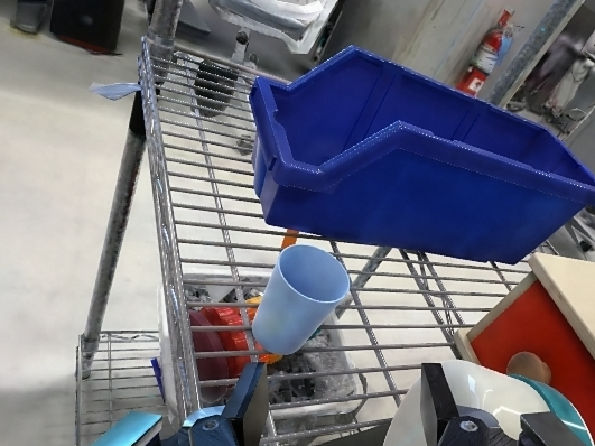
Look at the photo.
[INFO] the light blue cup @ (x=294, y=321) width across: 4.4 centimeters
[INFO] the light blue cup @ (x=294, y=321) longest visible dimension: 7.7 centimeters
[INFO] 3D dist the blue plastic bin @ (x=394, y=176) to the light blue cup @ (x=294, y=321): 16.1 centimeters
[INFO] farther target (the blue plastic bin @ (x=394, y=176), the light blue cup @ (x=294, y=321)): the blue plastic bin
